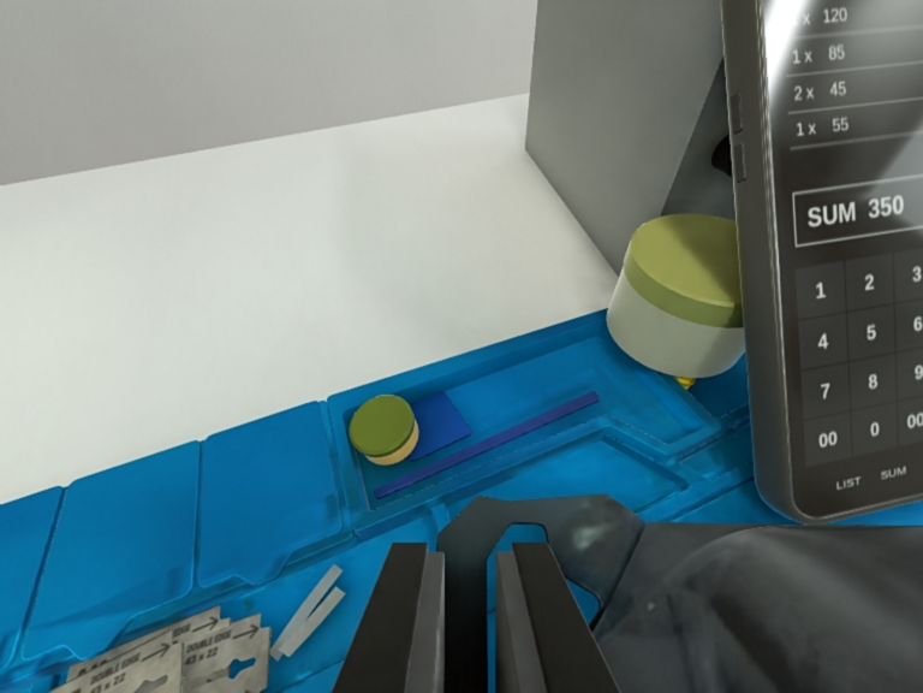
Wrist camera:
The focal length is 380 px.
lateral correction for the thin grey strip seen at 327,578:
left
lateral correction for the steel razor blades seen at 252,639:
left
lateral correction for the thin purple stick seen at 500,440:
right
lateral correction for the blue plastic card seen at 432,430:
left
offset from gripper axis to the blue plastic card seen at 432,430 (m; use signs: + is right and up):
-0.013, 0.016
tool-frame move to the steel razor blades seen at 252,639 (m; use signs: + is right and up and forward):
-0.057, -0.030, 0.032
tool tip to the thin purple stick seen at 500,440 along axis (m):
0.070
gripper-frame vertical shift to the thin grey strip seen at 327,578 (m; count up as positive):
-0.020
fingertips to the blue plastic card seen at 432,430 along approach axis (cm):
7.5
